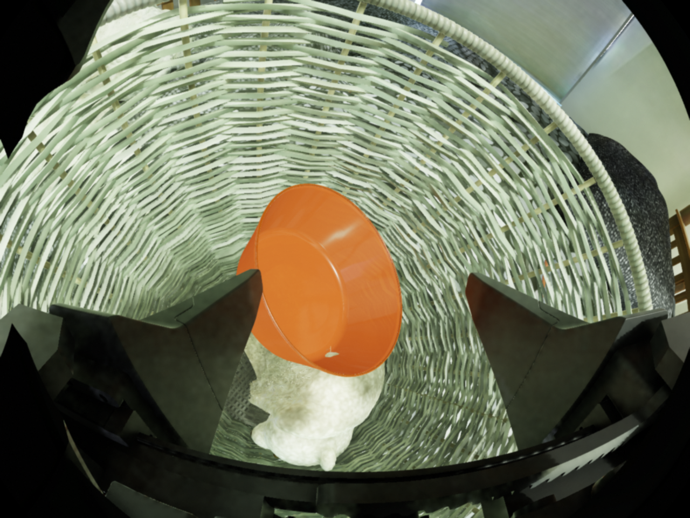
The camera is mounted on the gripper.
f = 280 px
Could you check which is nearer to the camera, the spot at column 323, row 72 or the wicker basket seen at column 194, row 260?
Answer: spot at column 323, row 72
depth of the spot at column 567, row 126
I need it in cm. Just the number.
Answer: 9.2
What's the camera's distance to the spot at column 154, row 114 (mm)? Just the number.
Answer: 91
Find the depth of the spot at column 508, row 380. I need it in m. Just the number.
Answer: 0.078
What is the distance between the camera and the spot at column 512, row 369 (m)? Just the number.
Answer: 0.076
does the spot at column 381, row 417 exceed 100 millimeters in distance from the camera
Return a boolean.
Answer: True
